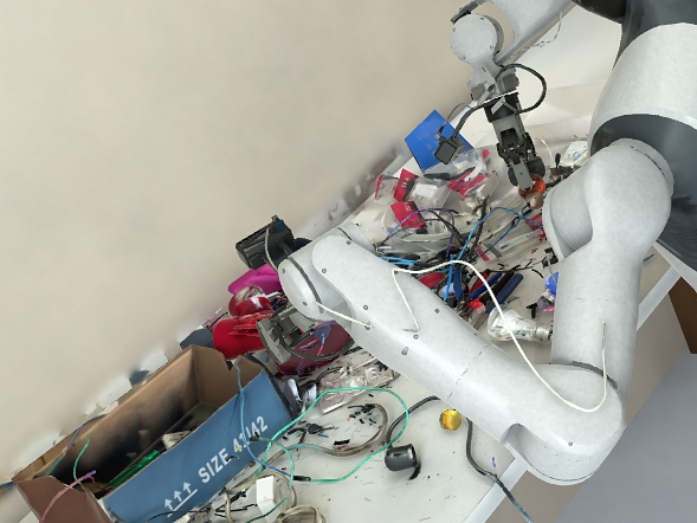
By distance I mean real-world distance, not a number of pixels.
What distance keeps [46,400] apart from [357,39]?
0.967 metres

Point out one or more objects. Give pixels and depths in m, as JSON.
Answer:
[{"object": "amber light bulb", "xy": [534, 195], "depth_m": 2.100}]

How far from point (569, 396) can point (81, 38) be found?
3.882 ft

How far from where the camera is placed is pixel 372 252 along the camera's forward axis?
1.465m

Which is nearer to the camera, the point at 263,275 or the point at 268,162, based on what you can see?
the point at 263,275

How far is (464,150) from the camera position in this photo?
2512 mm

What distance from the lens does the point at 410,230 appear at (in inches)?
92.64

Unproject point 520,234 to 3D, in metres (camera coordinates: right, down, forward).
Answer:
(0.290, -0.045, 2.247)

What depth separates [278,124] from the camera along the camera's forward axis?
2509 mm

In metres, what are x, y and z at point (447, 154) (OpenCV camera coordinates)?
(0.158, -0.170, 2.109)

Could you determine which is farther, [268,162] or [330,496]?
[268,162]

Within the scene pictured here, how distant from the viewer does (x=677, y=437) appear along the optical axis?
10.513 feet

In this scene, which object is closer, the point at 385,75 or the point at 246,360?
the point at 246,360

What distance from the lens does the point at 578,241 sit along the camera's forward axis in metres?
1.547

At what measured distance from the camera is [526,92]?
2.804 meters

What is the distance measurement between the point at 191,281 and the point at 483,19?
2.337ft

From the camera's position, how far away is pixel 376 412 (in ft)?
6.485

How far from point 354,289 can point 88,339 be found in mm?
923
